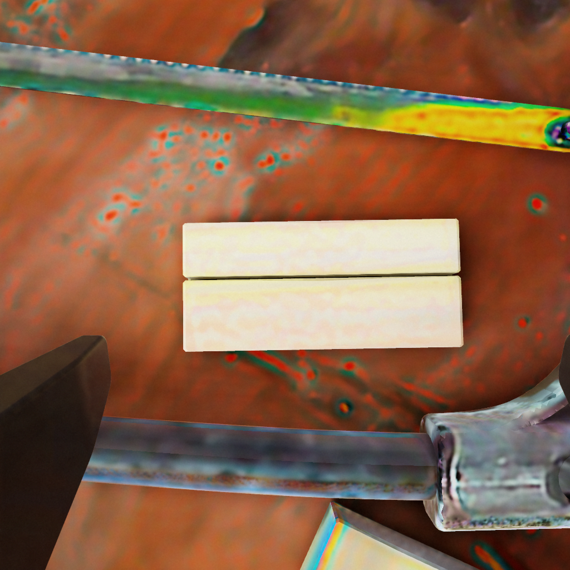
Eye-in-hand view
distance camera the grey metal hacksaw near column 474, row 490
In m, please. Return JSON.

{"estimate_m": 0.140}

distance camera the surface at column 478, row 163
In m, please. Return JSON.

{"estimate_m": 0.173}

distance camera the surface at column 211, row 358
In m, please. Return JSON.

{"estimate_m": 0.169}

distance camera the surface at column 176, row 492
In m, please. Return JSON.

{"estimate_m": 0.166}

